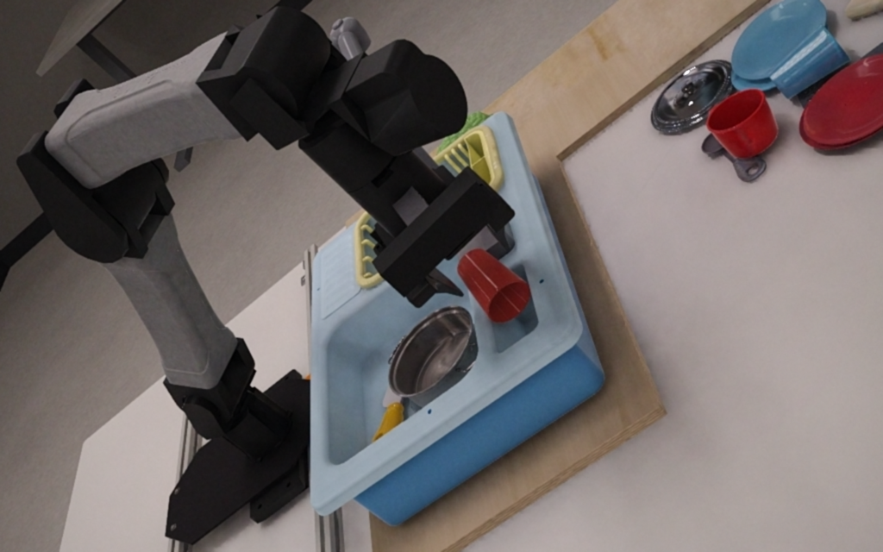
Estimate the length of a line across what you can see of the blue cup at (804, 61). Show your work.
Real size: about 3.5 cm
Edge pixels: (794, 48), (819, 79)
Size in the image = sqrt((819 - 794)^2 + (79 - 48)^2) = 40 px
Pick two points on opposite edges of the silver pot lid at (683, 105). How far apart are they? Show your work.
Real size: about 9.6 cm
Edge pixels: (658, 131), (728, 61)
Size in the image = sqrt((728 - 658)^2 + (131 - 61)^2) = 99 px
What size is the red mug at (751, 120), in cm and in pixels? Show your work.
Real size: about 5.2 cm
Edge pixels: (716, 138), (771, 111)
Size in the image = sqrt((771 - 716)^2 + (138 - 111)^2) = 61 px
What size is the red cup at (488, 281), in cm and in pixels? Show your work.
Real size: about 6.7 cm
Edge pixels: (463, 256), (520, 312)
Size in the image = sqrt((520 - 463)^2 + (312 - 256)^2) = 80 px
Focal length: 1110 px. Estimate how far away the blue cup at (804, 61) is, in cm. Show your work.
Depth = focal length * real size / size in the image = 1110 * 3.5 / 40 = 97.1 cm
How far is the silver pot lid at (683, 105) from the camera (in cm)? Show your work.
Depth = focal length * real size / size in the image = 1110 * 9.6 / 99 = 107.6 cm
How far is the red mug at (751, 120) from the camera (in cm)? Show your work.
Depth = focal length * real size / size in the image = 1110 * 5.2 / 61 = 94.6 cm
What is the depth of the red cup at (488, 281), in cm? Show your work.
Depth = focal length * real size / size in the image = 1110 * 6.7 / 80 = 93.0 cm
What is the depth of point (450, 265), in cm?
106.3
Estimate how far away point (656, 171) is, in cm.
106.9
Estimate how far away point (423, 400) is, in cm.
98.2
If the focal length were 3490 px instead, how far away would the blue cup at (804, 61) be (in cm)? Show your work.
Depth = focal length * real size / size in the image = 3490 * 3.5 / 40 = 305.4 cm
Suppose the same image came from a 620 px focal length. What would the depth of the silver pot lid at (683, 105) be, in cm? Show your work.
Depth = focal length * real size / size in the image = 620 * 9.6 / 99 = 60.1 cm
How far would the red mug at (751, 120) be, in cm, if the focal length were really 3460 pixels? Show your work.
Depth = focal length * real size / size in the image = 3460 * 5.2 / 61 = 295.0 cm
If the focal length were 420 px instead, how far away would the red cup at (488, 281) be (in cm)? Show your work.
Depth = focal length * real size / size in the image = 420 * 6.7 / 80 = 35.2 cm
